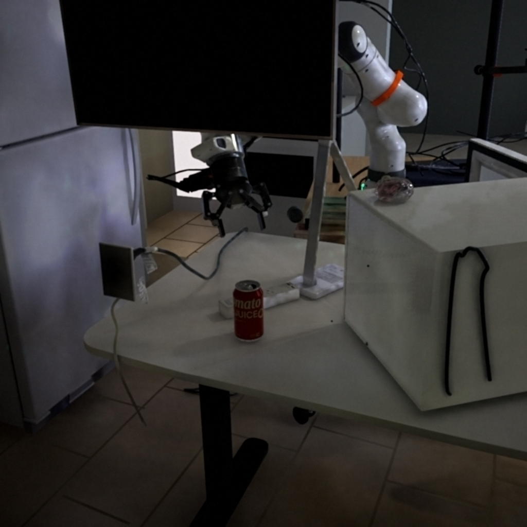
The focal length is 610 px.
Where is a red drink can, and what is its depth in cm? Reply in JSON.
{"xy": [246, 290], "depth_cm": 127.2}
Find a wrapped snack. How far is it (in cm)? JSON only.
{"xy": [390, 189], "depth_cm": 116.7}
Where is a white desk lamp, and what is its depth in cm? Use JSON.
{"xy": [320, 280], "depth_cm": 156.1}
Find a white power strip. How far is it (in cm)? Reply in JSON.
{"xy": [269, 297], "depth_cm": 144.9}
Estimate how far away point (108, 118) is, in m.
1.041
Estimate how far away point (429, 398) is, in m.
1.043
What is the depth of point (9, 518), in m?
1.841
